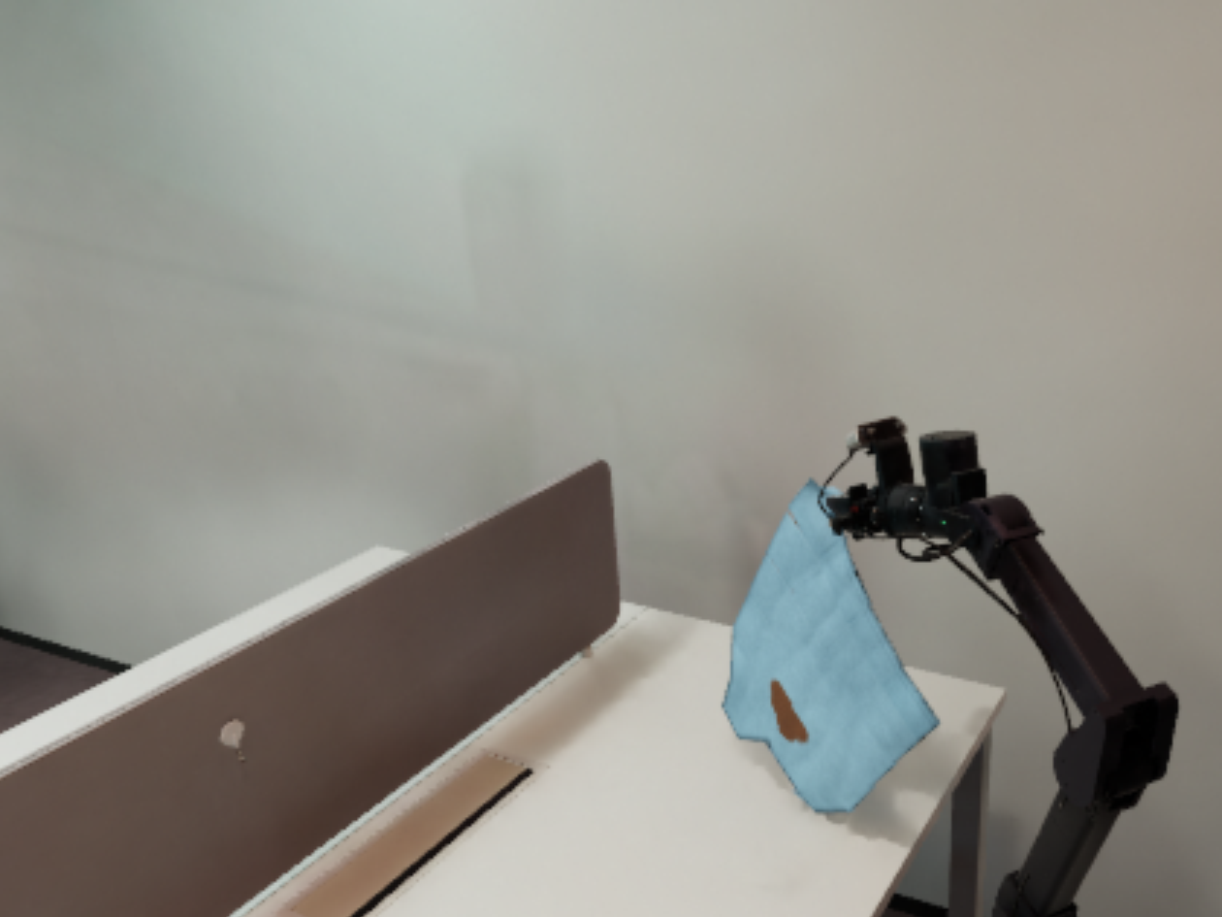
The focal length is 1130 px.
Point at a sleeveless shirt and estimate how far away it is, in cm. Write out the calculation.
Pixel: (821, 691)
Endpoints: (763, 556), (865, 797)
Size in pixels = sqrt((865 - 763)^2 + (797 - 556)^2) = 262 px
True size ≈ 33.6 cm
Depth = focal length * true size / size in pixels = 1130 * 33.6 / 262 = 144.9 cm
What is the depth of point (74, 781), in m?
1.174
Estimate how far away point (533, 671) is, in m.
1.856
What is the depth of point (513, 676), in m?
1.809
